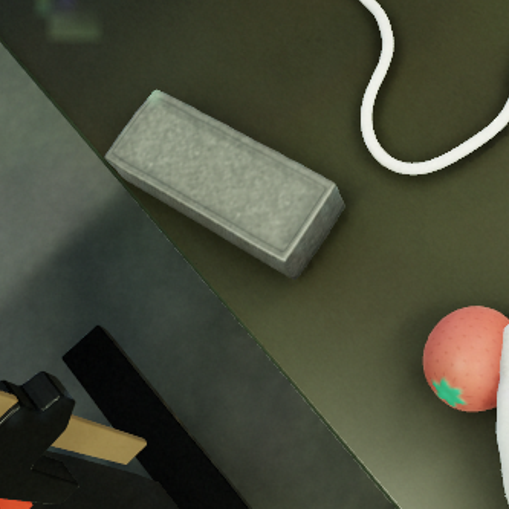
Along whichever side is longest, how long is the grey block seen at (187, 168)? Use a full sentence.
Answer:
In the real world, the longest dimension of the grey block seen at (187, 168) is about 5.1 inches.
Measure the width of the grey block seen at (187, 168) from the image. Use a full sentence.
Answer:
The span of the grey block seen at (187, 168) from edge to edge is 2.1 inches.
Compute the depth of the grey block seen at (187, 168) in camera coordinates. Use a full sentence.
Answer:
The distance from the camera to the grey block seen at (187, 168) is 16.9 inches.
